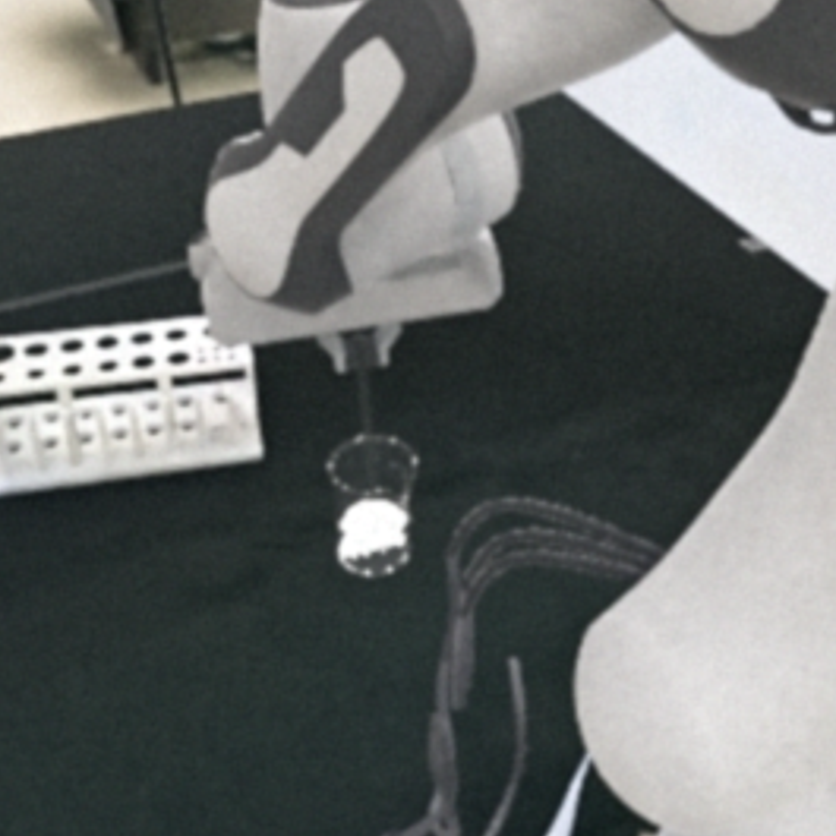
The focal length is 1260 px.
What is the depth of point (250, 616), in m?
0.99
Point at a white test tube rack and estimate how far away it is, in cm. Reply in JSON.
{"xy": [235, 418], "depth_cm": 110.3}
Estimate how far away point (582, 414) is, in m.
1.21
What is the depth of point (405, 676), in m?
0.96
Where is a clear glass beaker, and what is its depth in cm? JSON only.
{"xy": [380, 528], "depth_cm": 99.4}
